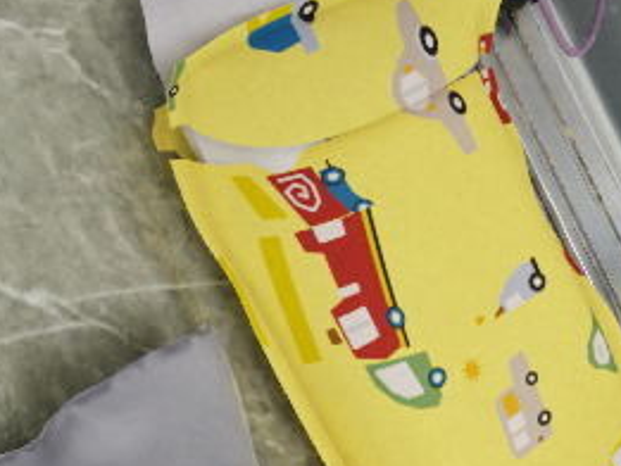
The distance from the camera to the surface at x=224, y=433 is 4 ft.
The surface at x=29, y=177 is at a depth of 4 ft.
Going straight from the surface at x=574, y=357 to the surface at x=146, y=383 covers 1 ft.
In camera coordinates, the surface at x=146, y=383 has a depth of 4 ft.
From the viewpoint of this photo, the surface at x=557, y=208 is 5 ft away.
